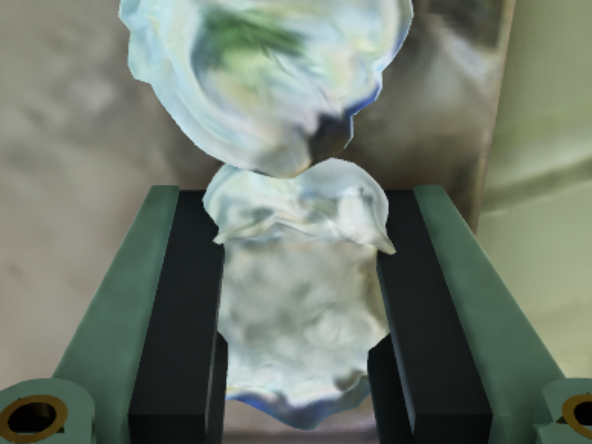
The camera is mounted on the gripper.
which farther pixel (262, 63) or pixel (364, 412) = pixel (364, 412)
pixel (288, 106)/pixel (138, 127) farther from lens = pixel (138, 127)
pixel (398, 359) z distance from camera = 8.6 cm
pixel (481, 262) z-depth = 9.9 cm
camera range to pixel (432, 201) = 11.4 cm
